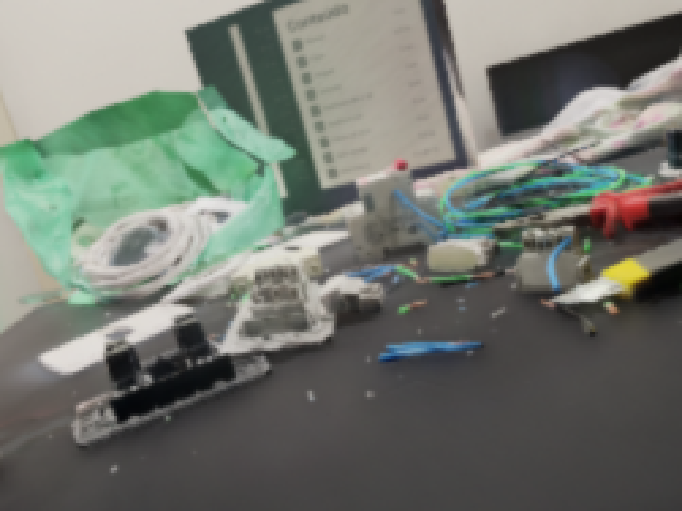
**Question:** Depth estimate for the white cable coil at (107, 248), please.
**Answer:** ~28.8in

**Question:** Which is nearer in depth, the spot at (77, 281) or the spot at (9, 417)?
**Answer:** The spot at (9, 417)

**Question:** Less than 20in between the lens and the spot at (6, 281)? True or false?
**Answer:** False

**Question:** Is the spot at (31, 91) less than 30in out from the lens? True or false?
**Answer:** False

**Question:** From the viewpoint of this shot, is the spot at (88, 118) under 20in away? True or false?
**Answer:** False

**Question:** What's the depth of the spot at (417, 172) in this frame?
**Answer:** ~29.8in

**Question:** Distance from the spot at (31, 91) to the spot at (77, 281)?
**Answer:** ~24.3in

